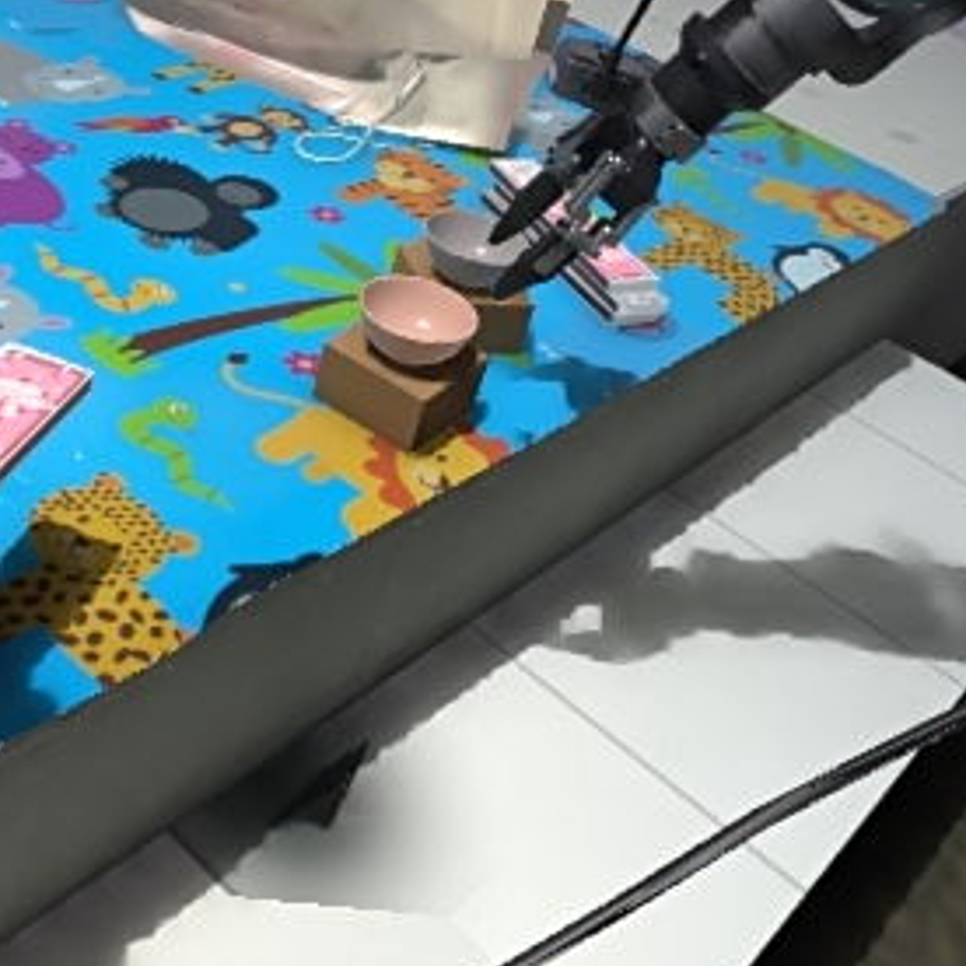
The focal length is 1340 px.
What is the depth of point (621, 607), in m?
1.139
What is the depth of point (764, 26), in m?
0.749
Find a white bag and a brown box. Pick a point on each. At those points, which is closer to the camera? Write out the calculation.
White bag: pixel (400, 1), depth ≈ 129.6 cm
Brown box: pixel (456, 379), depth ≈ 87.2 cm
Compare the depths: 87.2 < 129.6
Closer to the camera: brown box
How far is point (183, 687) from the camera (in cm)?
77.7
